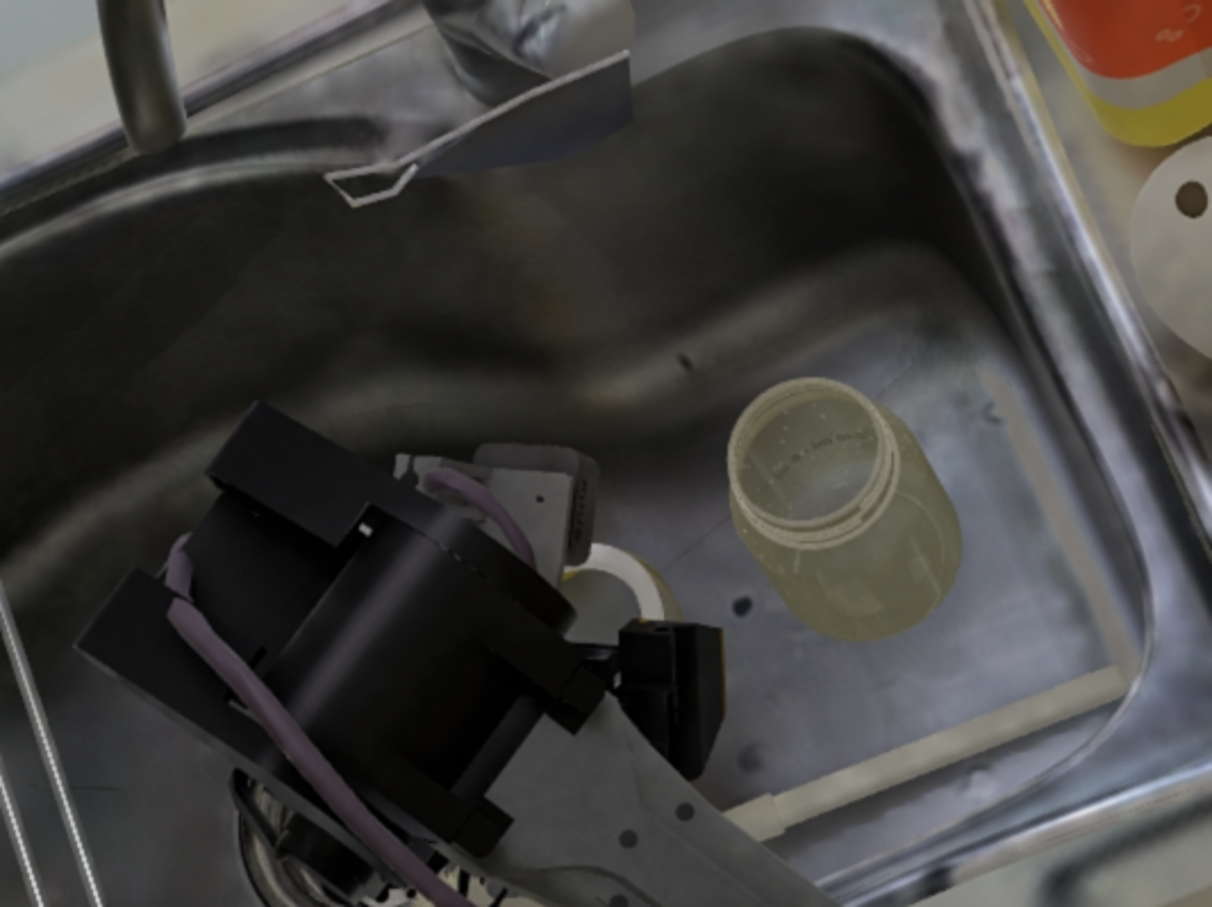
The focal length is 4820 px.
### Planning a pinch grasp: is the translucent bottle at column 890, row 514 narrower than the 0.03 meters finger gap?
no

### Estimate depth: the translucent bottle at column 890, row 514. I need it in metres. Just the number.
1.8

